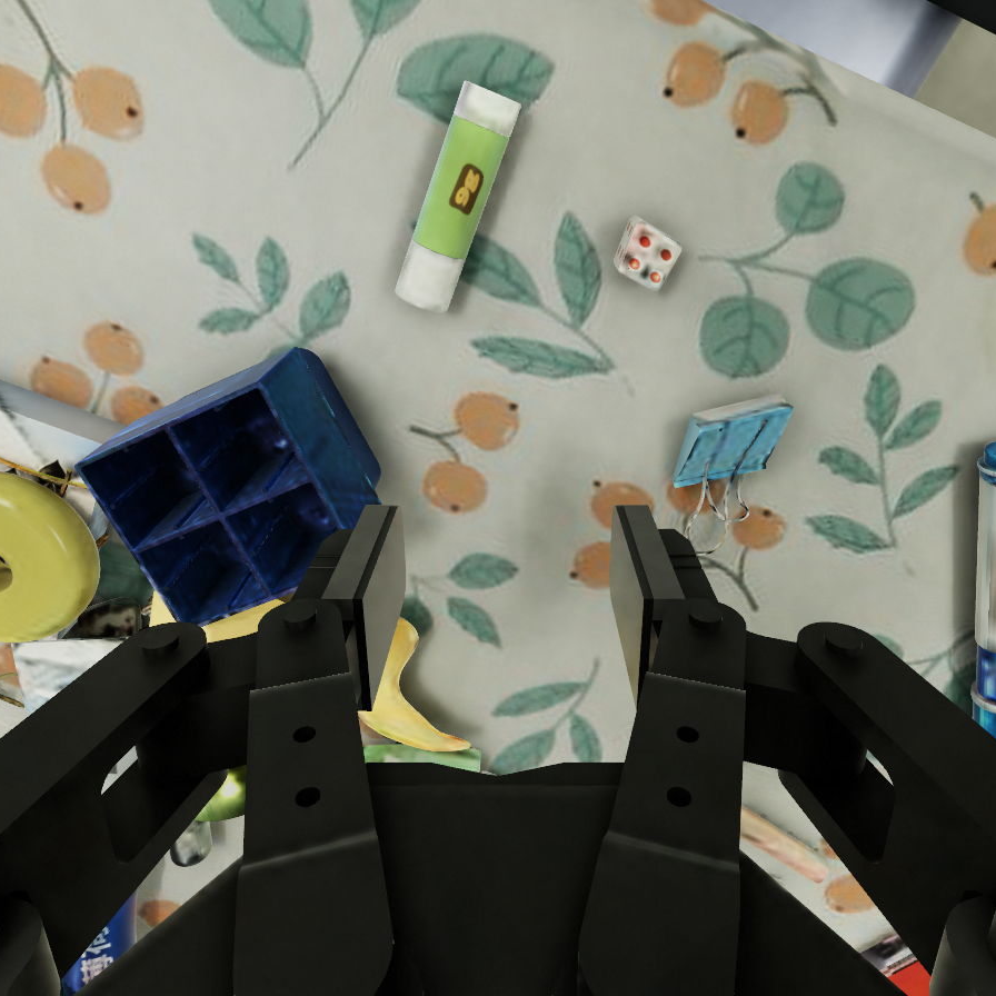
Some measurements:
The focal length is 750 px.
the blue binder clip near (703, 457) from gripper fingertips: 5 inches.
pre-approach fingertip alignment for the green glue stick near (474, 176): 0 inches left; 3 inches up.
the spot at (583, 348) in-plane gripper correction: 1 inch right; 1 inch up.
the green glue stick near (474, 176) depth estimate: 9 inches.
the spot at (121, 318) distance from fingertips: 7 inches.
the spot at (276, 520) left or right of hand: Left.
the spot at (276, 520) distance along gripper axis: 3 inches.
